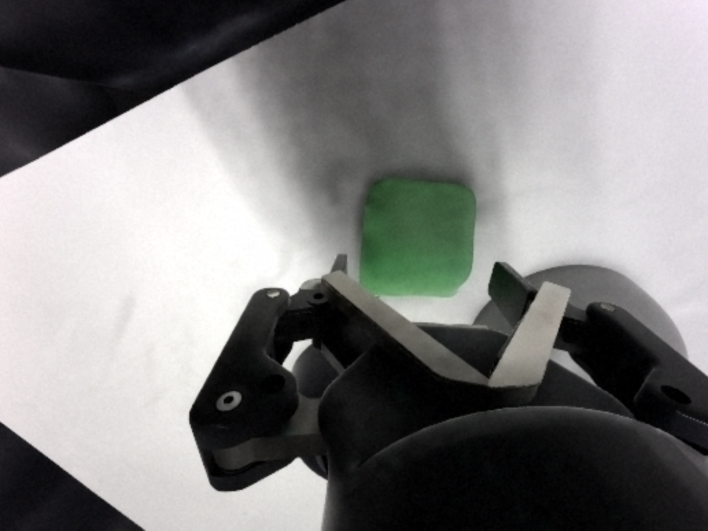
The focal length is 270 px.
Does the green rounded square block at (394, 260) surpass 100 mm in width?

No

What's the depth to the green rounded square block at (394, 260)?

About 17.6 cm.

